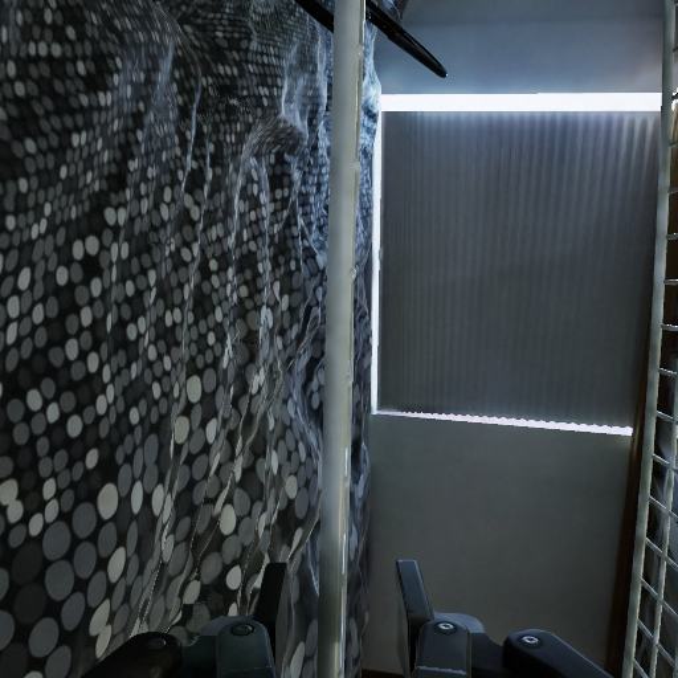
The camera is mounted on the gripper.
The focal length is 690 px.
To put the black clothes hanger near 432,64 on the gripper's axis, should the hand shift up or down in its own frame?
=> up
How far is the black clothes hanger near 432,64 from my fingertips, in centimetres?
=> 44.6
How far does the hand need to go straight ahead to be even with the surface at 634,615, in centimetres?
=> 21.9
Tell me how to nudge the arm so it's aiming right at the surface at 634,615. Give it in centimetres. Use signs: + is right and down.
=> (+18.7, +12.6)
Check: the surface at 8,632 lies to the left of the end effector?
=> yes
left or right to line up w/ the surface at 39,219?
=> left
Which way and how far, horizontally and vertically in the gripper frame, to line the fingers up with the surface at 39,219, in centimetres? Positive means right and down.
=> (-16.7, -12.1)
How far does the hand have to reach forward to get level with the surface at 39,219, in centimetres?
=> 18.9
